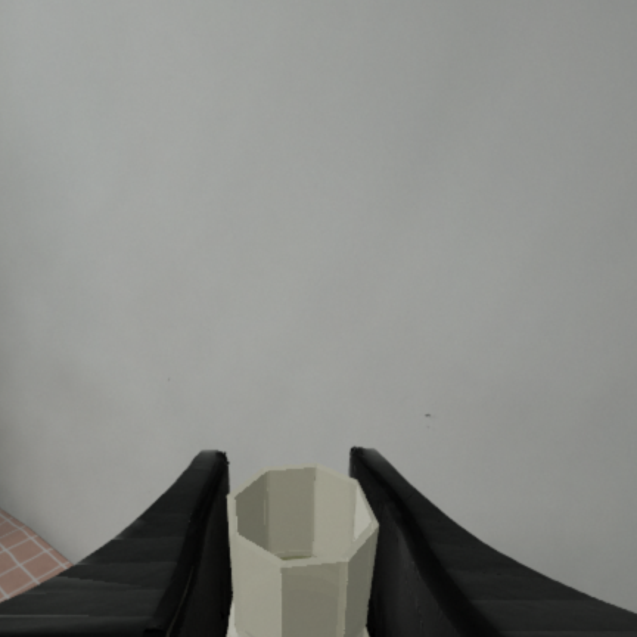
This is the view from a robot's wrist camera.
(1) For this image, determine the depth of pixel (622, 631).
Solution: approx. 0.049 meters
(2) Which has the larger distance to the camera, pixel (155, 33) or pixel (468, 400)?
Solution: pixel (155, 33)
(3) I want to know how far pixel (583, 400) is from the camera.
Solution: approx. 0.293 meters
